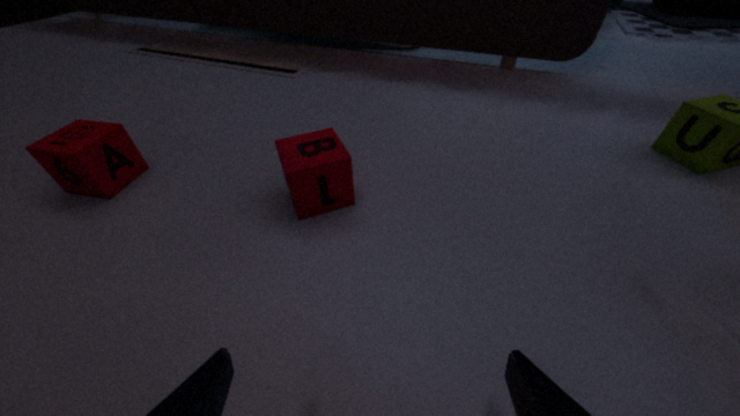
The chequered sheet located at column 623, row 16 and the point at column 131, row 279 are 1.021 m apart.
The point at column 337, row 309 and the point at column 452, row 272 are 0.085 m apart.
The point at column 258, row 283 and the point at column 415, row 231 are 0.124 m apart.
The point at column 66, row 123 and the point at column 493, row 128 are 0.536 m apart.
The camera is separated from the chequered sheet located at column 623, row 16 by 0.703 m.
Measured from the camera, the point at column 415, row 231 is 0.245 m away.
